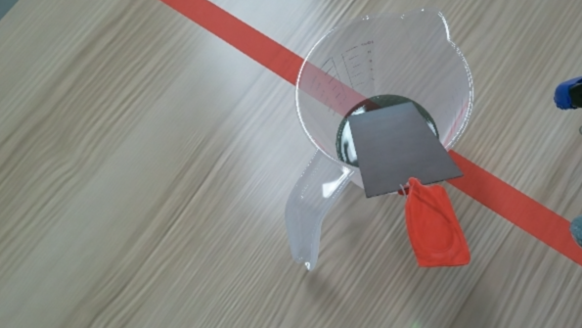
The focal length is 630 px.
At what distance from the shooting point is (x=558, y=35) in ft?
1.375

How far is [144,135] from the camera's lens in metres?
0.445

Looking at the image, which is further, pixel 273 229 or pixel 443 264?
pixel 273 229

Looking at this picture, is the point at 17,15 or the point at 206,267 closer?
the point at 206,267

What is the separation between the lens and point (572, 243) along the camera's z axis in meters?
0.377

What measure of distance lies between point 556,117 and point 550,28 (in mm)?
65

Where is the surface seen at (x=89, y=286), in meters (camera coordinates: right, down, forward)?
(-0.130, 0.079, 0.417)

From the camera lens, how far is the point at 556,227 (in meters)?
0.381

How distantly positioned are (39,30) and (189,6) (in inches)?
4.62

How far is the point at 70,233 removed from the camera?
16.97 inches

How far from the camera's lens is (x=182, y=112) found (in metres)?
0.446

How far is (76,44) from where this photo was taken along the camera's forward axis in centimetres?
47.8

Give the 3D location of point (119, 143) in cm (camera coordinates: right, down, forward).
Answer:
(-11.9, -1.4, 44.6)

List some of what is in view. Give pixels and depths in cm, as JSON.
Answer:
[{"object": "red strip", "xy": [413, 155], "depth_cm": 31.4}, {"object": "clear measuring cup", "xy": [353, 63], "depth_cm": 38.0}]

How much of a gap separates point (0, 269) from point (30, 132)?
0.097m

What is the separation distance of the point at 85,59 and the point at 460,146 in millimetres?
278

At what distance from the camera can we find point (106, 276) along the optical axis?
0.418 metres

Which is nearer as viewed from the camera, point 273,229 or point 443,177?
point 443,177
